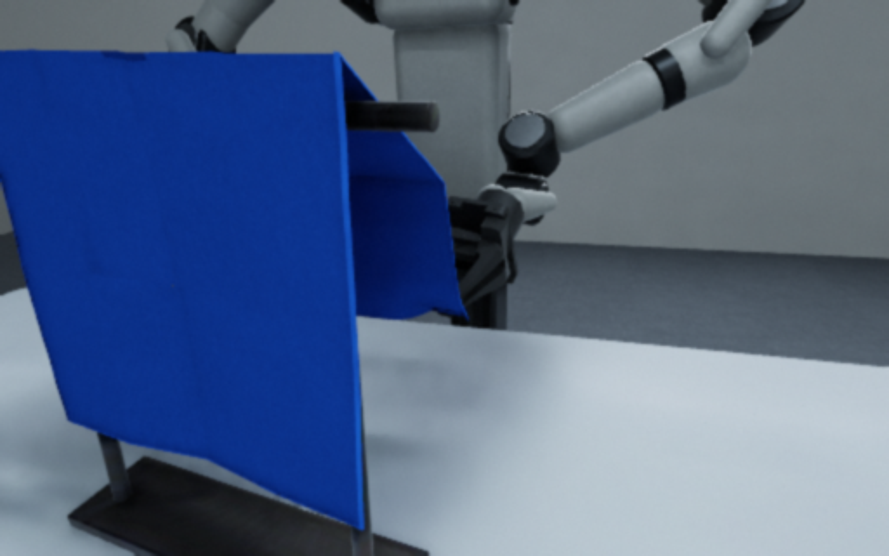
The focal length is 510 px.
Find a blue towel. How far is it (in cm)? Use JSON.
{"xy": [257, 403], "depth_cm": 35.5}
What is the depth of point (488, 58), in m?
0.740
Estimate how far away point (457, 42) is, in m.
0.744
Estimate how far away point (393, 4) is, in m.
0.726
